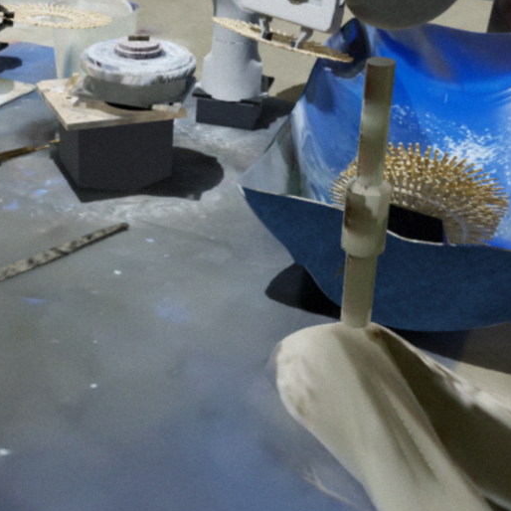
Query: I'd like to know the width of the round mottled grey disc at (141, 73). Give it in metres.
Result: 0.16 m
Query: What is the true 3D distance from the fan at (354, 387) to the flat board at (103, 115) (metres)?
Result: 0.76 m
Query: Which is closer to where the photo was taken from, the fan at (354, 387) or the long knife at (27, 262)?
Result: The fan
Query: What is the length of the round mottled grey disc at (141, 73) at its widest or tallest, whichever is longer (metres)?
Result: 0.24 m
